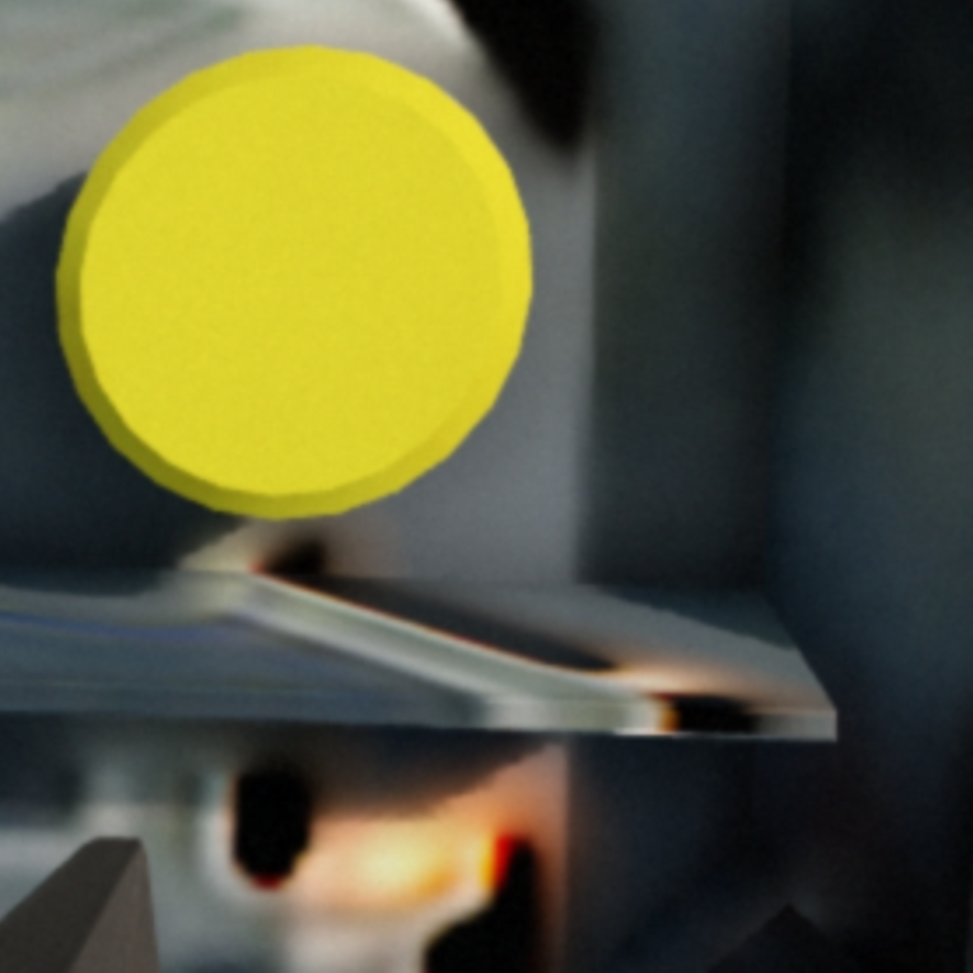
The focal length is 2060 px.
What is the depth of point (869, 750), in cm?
15.0
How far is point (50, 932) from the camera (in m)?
0.098
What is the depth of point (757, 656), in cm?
14.6
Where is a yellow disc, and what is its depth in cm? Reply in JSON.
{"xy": [351, 320], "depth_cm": 13.7}
